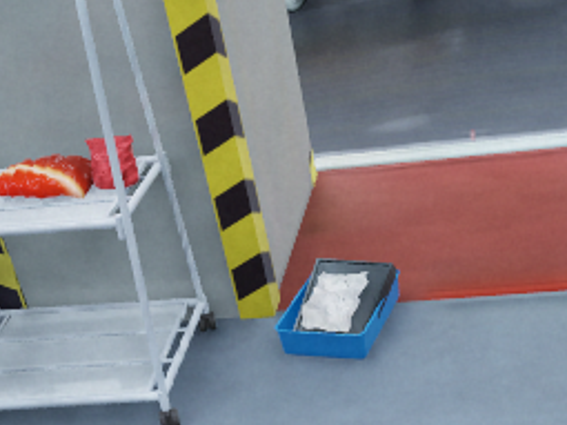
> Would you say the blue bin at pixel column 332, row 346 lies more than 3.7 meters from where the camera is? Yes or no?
No.
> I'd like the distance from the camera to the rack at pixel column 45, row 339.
In this image, the depth of the rack at pixel column 45, row 339 is roughly 2.58 meters.
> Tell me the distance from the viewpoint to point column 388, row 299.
The depth of point column 388, row 299 is 2.53 meters.
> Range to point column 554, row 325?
From the lens, point column 554, row 325 is about 2.40 meters away.
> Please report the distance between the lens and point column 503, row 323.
The distance between the lens and point column 503, row 323 is 2.44 meters.
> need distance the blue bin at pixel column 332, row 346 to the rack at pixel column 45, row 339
The actual distance between the blue bin at pixel column 332, row 346 and the rack at pixel column 45, row 339 is close to 0.69 meters.
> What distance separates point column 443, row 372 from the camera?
Point column 443, row 372 appears at a camera distance of 2.31 meters.
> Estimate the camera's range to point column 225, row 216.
The z-distance from the camera to point column 225, row 216 is 2.53 meters.
